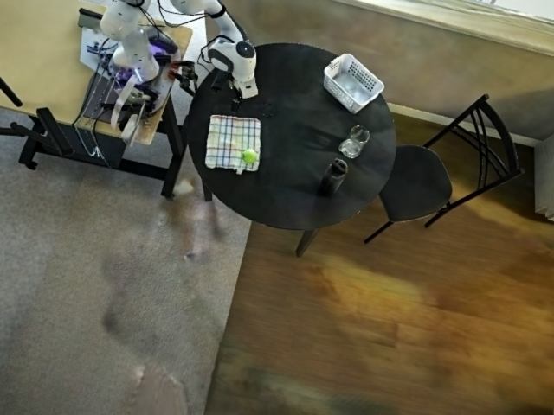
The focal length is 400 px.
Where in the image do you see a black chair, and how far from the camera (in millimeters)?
[412,198], 2279 millimeters

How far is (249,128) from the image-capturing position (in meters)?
2.004

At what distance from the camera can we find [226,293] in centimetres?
247.2

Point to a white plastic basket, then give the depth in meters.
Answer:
[352, 88], 2.149 meters

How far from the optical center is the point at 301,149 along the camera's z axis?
199.9 centimetres

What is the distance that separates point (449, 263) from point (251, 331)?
1.390 metres

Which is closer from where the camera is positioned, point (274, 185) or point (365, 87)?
point (274, 185)

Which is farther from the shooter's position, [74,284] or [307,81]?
[74,284]

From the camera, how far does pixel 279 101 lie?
2077 mm

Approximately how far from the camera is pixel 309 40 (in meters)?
2.560

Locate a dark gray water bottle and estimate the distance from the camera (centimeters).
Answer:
(327,188), 182.7 centimeters

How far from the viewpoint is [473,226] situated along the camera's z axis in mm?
2804

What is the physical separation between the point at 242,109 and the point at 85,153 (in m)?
1.099

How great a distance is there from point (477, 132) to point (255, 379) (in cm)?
186.1

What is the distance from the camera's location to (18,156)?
2620 mm

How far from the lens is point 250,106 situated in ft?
6.721

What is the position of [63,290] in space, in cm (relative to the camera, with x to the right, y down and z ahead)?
(-126.2, 48.9, 238.0)

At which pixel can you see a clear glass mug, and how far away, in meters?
(353, 150), 1.937 meters

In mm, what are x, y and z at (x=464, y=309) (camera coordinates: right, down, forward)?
(1212, 658, 2602)

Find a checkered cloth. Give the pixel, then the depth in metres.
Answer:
(228, 134), 1.980 metres

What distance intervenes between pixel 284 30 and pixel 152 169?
3.975 ft
